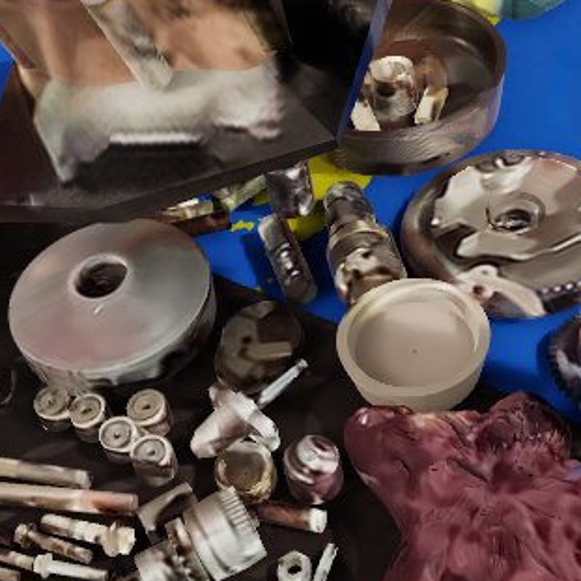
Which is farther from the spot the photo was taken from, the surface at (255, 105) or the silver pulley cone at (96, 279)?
The silver pulley cone at (96, 279)

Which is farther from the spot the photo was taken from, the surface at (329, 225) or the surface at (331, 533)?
The surface at (329, 225)

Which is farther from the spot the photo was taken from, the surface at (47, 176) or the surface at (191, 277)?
The surface at (191, 277)

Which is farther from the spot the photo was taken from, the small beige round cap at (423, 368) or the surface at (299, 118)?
The small beige round cap at (423, 368)

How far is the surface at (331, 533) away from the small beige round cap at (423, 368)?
About 9.4 cm

